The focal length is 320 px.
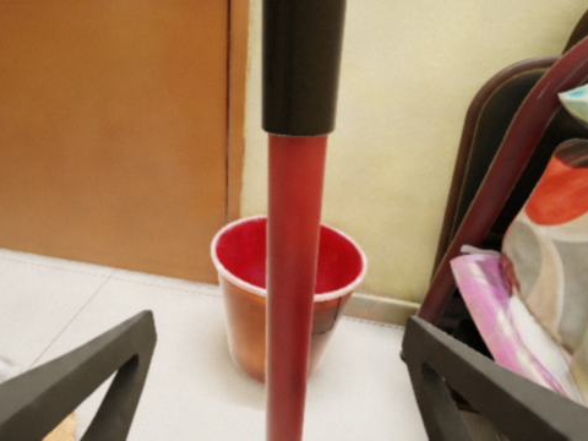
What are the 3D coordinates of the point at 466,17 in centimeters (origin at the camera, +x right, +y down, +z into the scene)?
(29.2, -34.8, 57.3)

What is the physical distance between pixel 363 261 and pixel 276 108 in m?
0.59

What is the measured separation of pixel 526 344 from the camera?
0.44m

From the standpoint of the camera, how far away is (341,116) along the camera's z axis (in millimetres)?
670

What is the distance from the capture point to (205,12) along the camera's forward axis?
597mm

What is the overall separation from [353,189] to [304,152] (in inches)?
26.49

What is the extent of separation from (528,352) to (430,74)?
1.581ft

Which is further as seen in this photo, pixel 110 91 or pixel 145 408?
pixel 110 91

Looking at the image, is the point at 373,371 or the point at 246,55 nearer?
the point at 246,55

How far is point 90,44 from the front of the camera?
2.088 feet

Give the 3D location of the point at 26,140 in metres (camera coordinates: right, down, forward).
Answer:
(-0.687, -0.206, 0.758)

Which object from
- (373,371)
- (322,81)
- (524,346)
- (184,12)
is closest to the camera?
(322,81)

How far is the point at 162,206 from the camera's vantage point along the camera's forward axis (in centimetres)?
82.6

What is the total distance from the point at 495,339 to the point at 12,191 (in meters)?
1.18

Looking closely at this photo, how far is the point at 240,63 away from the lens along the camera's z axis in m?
0.63

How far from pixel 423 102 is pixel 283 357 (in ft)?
2.12

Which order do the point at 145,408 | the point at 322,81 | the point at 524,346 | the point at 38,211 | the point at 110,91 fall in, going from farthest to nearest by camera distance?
the point at 38,211, the point at 110,91, the point at 145,408, the point at 524,346, the point at 322,81

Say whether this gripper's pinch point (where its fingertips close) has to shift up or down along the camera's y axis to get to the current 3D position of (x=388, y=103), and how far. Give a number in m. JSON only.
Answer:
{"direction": "up", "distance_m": 0.271}

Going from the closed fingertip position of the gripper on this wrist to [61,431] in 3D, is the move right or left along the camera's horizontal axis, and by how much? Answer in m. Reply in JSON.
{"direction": "left", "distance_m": 0.442}

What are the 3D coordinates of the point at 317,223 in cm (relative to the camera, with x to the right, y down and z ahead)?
(0.7, 0.1, 10.6)

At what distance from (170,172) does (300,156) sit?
0.76 metres

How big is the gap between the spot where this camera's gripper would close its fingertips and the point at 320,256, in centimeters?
69.0

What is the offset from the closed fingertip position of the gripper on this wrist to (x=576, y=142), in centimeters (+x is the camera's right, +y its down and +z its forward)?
(38.2, -14.3, 34.8)

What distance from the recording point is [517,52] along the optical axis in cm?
59.5

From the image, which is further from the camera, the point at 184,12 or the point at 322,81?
the point at 184,12

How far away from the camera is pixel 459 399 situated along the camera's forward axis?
0.74 m

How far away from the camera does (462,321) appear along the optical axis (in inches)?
29.95
